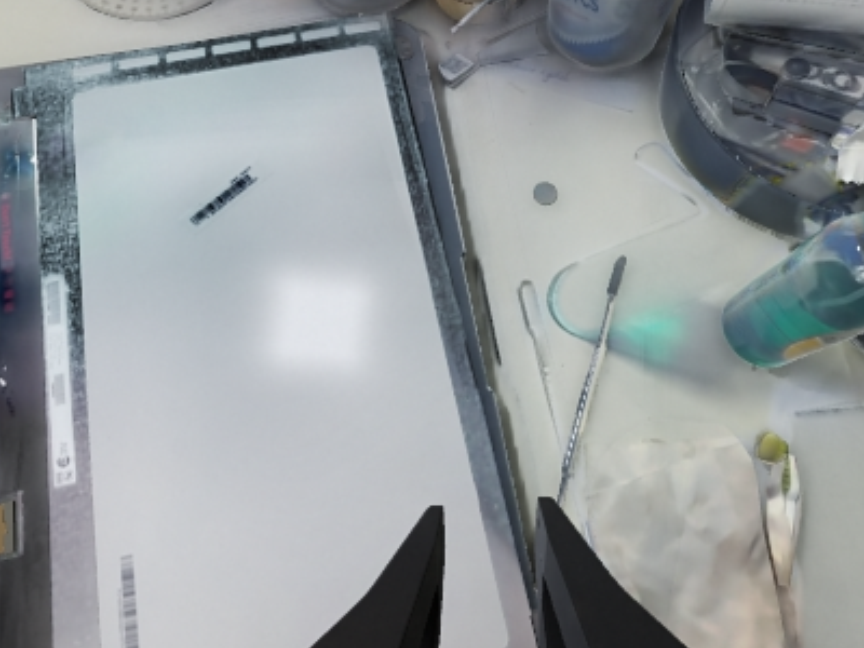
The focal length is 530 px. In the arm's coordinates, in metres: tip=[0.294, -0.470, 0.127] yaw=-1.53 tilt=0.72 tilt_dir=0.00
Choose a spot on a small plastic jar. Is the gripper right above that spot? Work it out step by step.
Small plastic jar: at (599, 7)
Spot straight below the gripper: (476, 502)
Offset right in the picture ≈ 0.060 m
Offset up in the picture ≈ 0.256 m
Picture right, in the arm's axes = (cos(yaw), sin(yaw)) = (cos(-1.53), sin(-1.53)) = (0.041, -0.999)
Picture up, in the arm's axes = (-sin(yaw), cos(yaw)) = (0.999, 0.041)
Move = offset right × picture right + offset up × picture up = 0.060 × (0.041, -0.999) + 0.256 × (0.999, 0.041) = (0.258, -0.049) m
Goal = tip + move = (0.294, -0.470) + (0.258, -0.049) = (0.552, -0.519) m
Distance to move = √(0.258² + (-0.049)²) = 0.263 m
Lined up (within 0.02 m)? 0.263 ≥ 0.02, so no
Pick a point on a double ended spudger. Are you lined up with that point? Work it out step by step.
Double ended spudger: at (610, 290)
Spot straight below the gripper: (476, 502)
Offset right in the picture ≈ 0.070 m
Offset up in the picture ≈ 0.109 m
Picture right, in the arm's axes = (cos(yaw), sin(yaw)) = (cos(-1.53), sin(-1.53)) = (0.041, -0.999)
Picture up, in the arm's axes = (-sin(yaw), cos(yaw)) = (0.999, 0.041)
Move = offset right × picture right + offset up × picture up = 0.070 × (0.041, -0.999) + 0.109 × (0.999, 0.041) = (0.112, -0.065) m
Goal = tip + move = (0.294, -0.470) + (0.112, -0.065) = (0.406, -0.535) m
Distance to move = √(0.112² + (-0.065)²) = 0.129 m
Lined up (within 0.02 m)? 0.129 ≥ 0.02, so no
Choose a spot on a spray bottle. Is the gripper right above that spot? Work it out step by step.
Spray bottle: at (839, 258)
Spot straight below the gripper: (476, 502)
Offset right in the picture ≈ 0.132 m
Offset up in the picture ≈ 0.092 m
Picture right, in the arm's axes = (cos(yaw), sin(yaw)) = (cos(-1.53), sin(-1.53)) = (0.041, -0.999)
Picture up, in the arm's axes = (-sin(yaw), cos(yaw)) = (0.999, 0.041)
Move = offset right × picture right + offset up × picture up = 0.132 × (0.041, -0.999) + 0.092 × (0.999, 0.041) = (0.097, -0.128) m
Goal = tip + move = (0.294, -0.470) + (0.097, -0.128) = (0.391, -0.598) m
Distance to move = √(0.097² + (-0.128)²) = 0.161 m
Lined up (within 0.02 m)? 0.161 ≥ 0.02, so no
